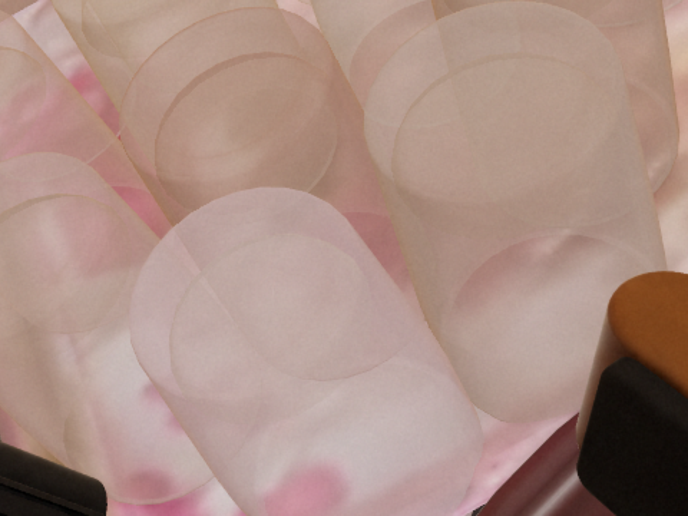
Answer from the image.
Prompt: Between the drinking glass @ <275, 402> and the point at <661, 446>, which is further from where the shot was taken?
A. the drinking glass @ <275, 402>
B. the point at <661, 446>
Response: A.

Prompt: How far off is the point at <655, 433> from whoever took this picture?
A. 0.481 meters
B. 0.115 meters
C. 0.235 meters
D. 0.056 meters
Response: B.

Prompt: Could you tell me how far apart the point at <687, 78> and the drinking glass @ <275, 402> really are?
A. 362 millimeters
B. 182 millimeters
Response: B.

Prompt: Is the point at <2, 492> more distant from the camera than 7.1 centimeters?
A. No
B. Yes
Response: B.

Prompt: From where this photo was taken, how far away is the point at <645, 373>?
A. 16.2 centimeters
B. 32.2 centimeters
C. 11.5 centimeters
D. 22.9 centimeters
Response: C.

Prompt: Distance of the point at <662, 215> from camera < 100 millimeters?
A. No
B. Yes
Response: A.

